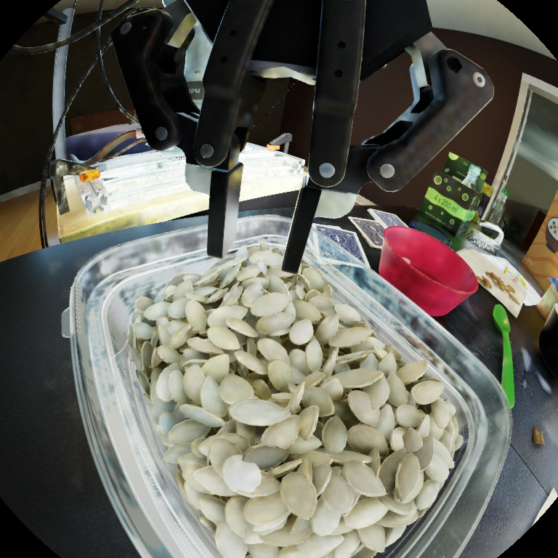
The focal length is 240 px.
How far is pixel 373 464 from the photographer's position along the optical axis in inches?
2.27

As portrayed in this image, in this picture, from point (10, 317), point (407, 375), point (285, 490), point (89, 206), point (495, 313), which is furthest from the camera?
point (89, 206)

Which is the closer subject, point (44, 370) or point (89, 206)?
point (44, 370)

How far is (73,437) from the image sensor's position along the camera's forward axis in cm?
7.9

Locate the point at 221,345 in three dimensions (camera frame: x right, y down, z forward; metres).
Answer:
(-0.024, 0.028, 0.098)

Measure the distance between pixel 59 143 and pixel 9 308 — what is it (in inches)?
23.22

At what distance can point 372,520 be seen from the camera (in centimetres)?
4.3

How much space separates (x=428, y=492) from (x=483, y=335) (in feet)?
0.769

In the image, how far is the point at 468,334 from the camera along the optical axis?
0.654 ft

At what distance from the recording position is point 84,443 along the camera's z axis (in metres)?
0.080

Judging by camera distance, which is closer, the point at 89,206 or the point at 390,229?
the point at 390,229

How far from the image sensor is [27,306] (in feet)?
0.424

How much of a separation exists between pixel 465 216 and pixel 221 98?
1.812 ft

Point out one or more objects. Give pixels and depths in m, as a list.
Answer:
- bottle carrier [454,212]: 0.423 m

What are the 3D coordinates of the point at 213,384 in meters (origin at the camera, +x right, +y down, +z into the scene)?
(-0.024, 0.038, 0.081)

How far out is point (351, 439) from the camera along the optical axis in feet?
0.221

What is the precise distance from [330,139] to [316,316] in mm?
80

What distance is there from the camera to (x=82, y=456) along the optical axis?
0.073 meters
